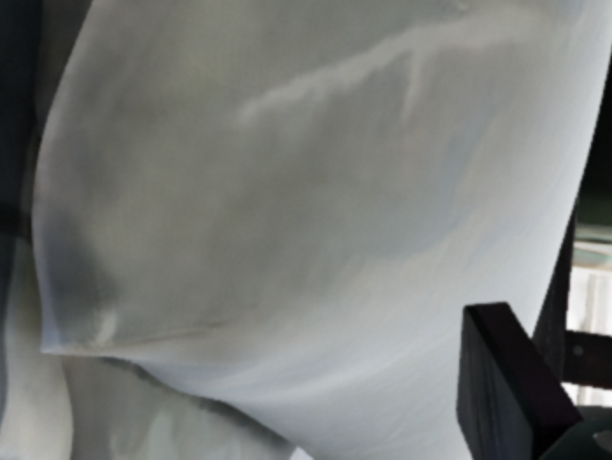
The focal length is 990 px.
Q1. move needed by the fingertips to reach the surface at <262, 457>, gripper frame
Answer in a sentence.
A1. Travel 2.1 cm to the right, 18.5 cm down and 22.8 cm forward.

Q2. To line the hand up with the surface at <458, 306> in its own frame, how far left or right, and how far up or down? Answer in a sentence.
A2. To line the gripper up with the surface at <458, 306> in its own frame, it should move 8.1 cm to the right and 6.4 cm down.

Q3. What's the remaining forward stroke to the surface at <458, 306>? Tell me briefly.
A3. 13.4 cm along the approach axis.

